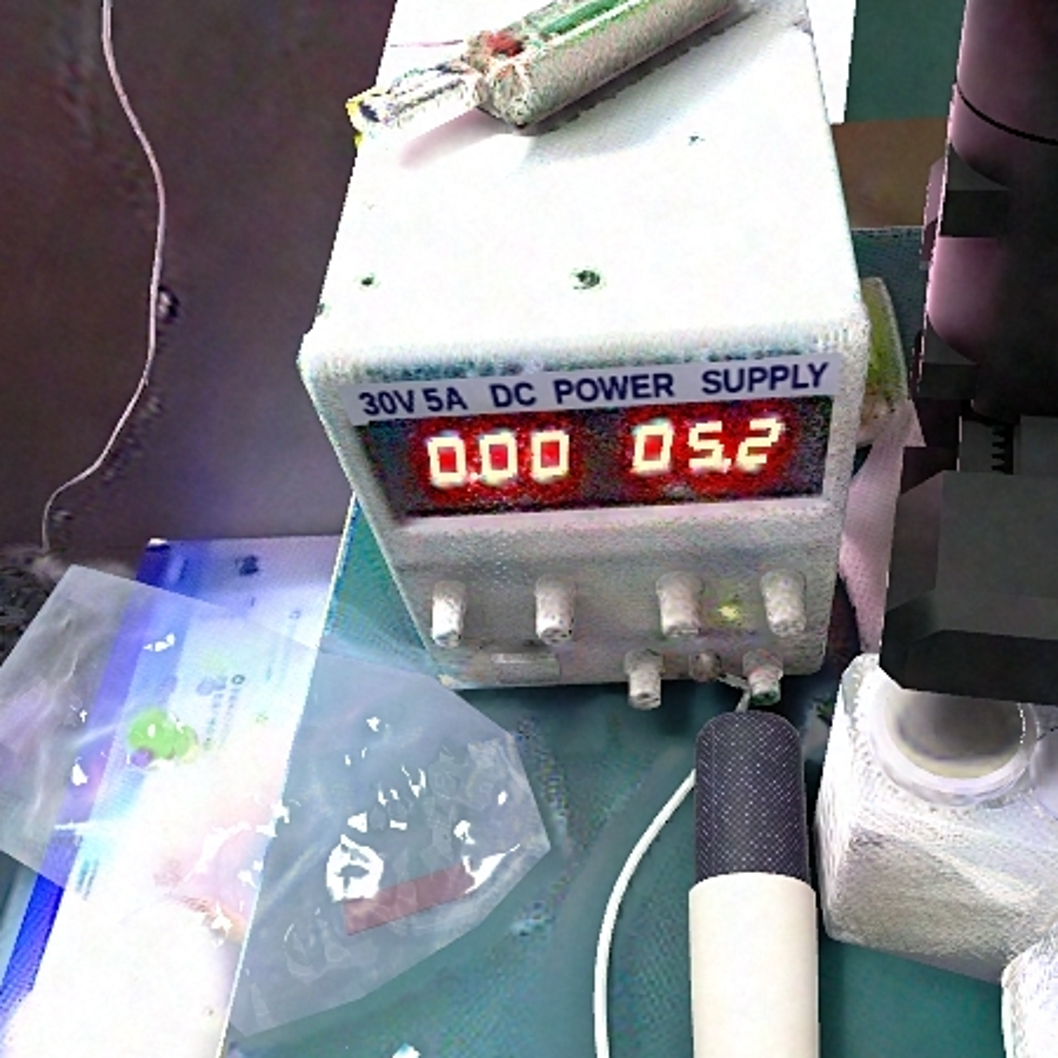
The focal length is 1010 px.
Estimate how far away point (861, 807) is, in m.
0.238
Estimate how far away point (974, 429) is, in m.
0.241
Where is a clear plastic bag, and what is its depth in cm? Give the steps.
Pixel: (367, 864)
Opposite edges: (123, 928), (315, 649)
Size in pixels = sqrt((315 - 123)^2 + (928 - 649)^2) = 339 px
True size: about 10.4 cm
Depth = focal length * true size / size in pixels = 1010 * 10.4 / 339 = 31.0 cm
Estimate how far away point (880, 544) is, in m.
0.355
